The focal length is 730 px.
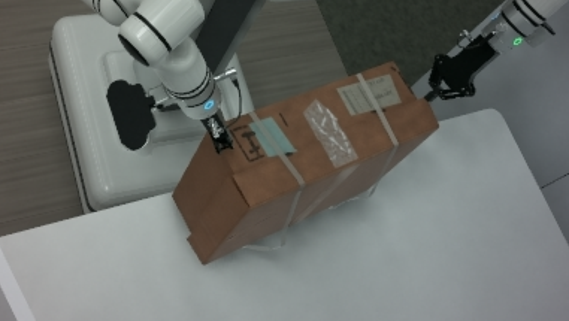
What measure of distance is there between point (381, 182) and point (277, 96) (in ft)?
3.116

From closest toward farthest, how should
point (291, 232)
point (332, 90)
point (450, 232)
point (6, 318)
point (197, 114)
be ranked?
point (6, 318)
point (197, 114)
point (332, 90)
point (291, 232)
point (450, 232)

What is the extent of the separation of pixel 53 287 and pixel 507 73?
112.7cm

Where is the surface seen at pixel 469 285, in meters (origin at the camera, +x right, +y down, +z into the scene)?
(0.377, 0.256, 1.524)

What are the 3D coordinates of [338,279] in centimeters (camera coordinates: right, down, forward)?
(10.3, 22.9, 142.2)

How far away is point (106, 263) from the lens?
4.175ft

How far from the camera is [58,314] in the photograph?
1212mm

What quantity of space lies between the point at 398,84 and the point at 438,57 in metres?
0.081

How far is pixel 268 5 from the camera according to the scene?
8.404 feet

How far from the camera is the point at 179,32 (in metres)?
0.767

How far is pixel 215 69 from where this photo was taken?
5.687 feet

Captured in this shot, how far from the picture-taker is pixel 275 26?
2.538m

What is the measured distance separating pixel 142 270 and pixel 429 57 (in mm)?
1738

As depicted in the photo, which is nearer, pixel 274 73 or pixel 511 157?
pixel 511 157

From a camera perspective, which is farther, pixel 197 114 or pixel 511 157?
pixel 511 157

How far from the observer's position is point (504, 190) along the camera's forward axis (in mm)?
1653

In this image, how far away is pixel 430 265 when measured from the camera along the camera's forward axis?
4.954ft
